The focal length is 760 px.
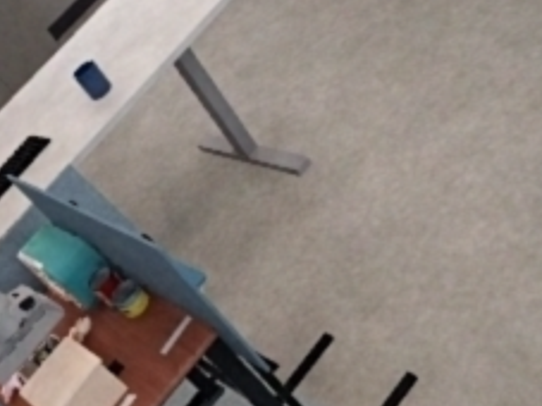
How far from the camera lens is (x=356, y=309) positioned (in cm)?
221.5

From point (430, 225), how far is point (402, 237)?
0.090m

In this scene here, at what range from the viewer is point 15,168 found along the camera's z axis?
7.396 feet

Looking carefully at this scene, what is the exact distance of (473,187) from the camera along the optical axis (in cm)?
232.8

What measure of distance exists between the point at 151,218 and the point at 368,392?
141.4 cm

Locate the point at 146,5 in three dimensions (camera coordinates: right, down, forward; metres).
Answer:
(-0.433, -0.677, 2.655)

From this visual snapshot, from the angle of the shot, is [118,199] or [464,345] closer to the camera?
[464,345]

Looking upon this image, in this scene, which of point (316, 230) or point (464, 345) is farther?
point (316, 230)

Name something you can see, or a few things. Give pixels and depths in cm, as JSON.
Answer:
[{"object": "wooden drawer box", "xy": [60, 390], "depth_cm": 138.4}, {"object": "teal toy microwave", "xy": [58, 268], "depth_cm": 160.9}]

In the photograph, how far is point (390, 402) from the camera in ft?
6.283

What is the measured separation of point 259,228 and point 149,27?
0.777 m

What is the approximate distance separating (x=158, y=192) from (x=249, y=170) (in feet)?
1.525

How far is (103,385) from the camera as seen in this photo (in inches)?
55.58

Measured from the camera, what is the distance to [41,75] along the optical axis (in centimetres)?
274.6

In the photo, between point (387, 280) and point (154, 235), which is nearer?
point (387, 280)

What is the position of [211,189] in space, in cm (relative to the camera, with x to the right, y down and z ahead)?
(-24.1, -5.1, 302.7)

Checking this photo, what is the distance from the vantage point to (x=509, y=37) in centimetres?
274.4

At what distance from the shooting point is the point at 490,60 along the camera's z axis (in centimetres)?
270.6
